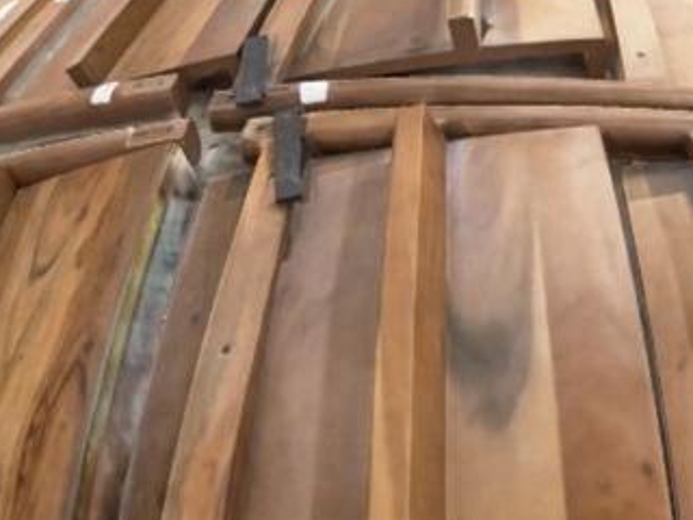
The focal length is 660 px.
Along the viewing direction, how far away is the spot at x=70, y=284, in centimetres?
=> approx. 44cm
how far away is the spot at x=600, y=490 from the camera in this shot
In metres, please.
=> approx. 0.28m
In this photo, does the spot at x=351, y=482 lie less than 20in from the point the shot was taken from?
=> yes
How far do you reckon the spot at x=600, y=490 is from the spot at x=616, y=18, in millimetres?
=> approx. 453mm
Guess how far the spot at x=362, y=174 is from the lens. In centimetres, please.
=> approx. 48cm
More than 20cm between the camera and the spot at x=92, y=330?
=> yes
